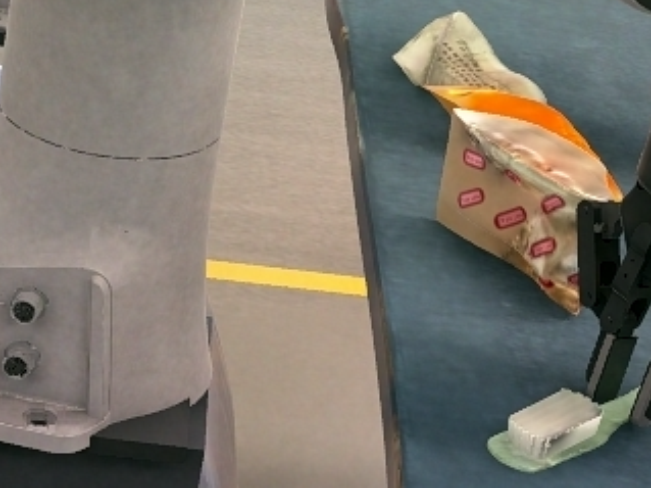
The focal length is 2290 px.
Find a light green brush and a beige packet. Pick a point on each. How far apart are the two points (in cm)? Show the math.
Light green brush: at (580, 423), depth ≈ 120.9 cm
Beige packet: at (523, 176), depth ≈ 135.9 cm
Gap in the image plane ≈ 13.2 cm
Depth gap = 135.9 - 120.9 = 15.0 cm
Total distance = √(gap in the image plane² + depth gap²) = √(13.2² + 15.0²) = 20.0 cm
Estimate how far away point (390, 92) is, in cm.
161.9
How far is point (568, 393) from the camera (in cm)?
123.8
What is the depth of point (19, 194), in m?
1.093
